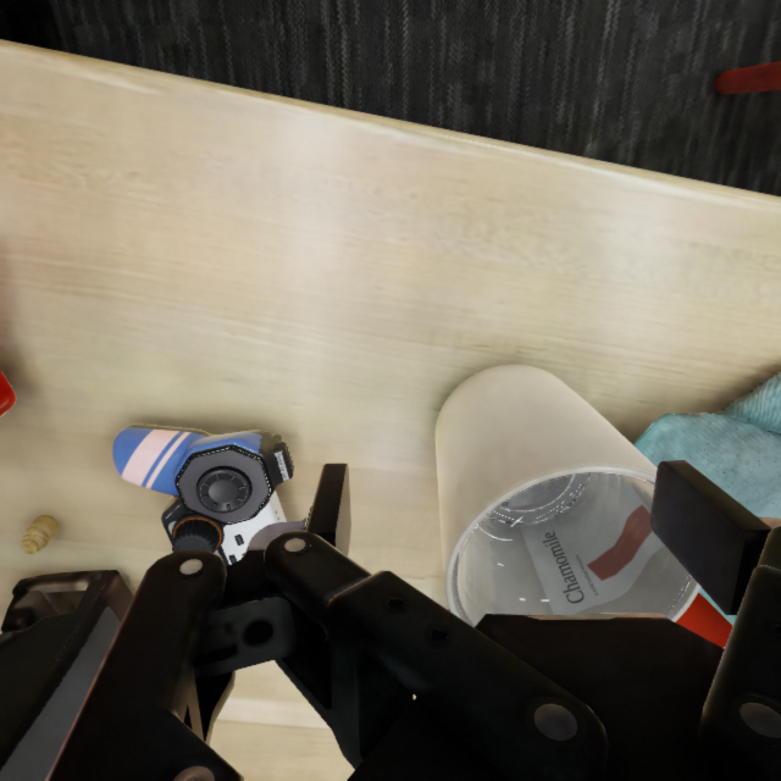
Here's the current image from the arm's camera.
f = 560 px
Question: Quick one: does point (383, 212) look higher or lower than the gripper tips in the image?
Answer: Higher

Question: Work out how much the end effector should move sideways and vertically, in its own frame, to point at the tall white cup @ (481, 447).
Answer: Right by 0.7 cm; down by 1.8 cm

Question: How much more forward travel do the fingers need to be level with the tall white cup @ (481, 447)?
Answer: Approx. 5.8 cm

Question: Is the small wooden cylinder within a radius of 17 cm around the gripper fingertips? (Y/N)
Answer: N

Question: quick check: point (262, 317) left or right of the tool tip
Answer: Left

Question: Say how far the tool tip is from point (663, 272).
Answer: Approx. 17.9 cm

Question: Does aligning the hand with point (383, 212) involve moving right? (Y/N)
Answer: N

